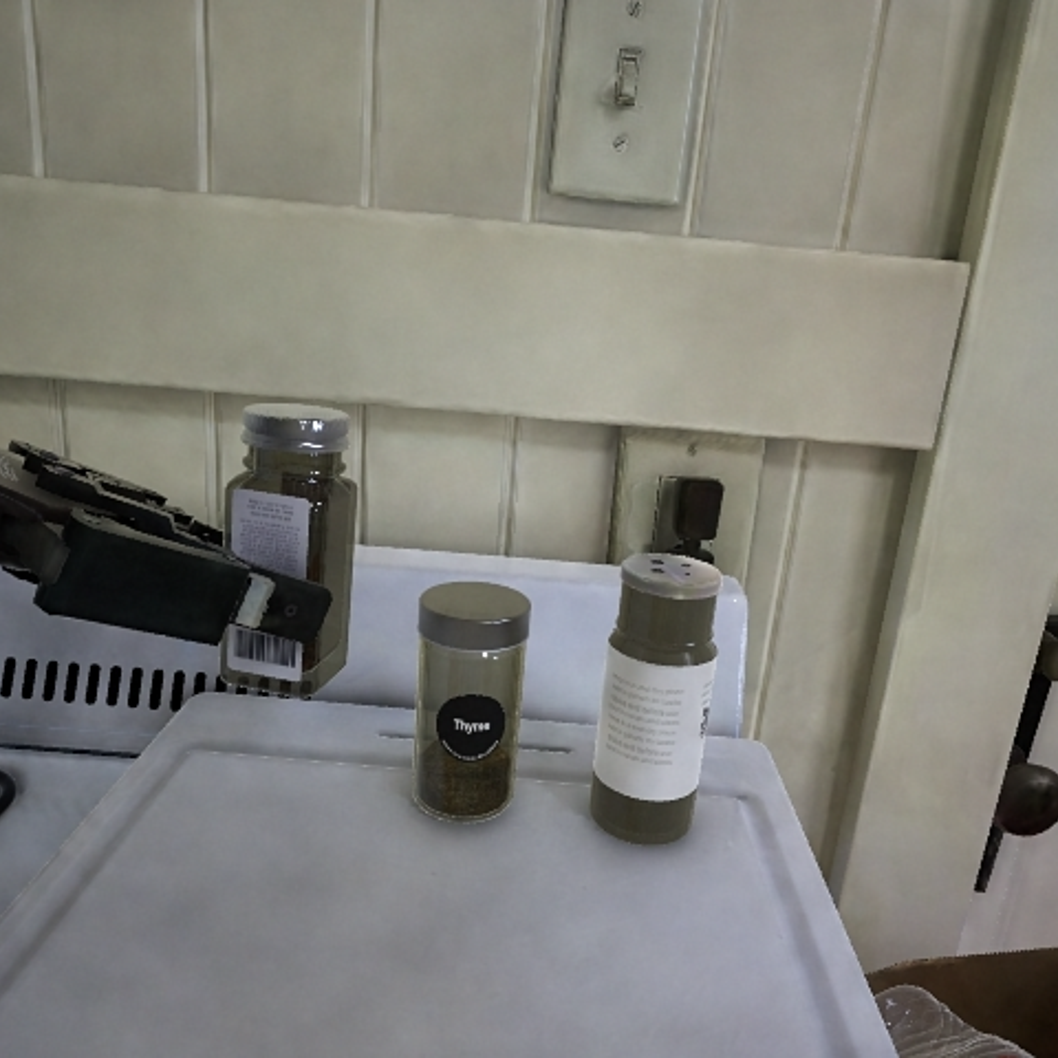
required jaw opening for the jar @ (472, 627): 0.042 m
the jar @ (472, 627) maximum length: 0.096 m
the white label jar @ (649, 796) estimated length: 0.116 m
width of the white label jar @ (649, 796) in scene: 0.042 m
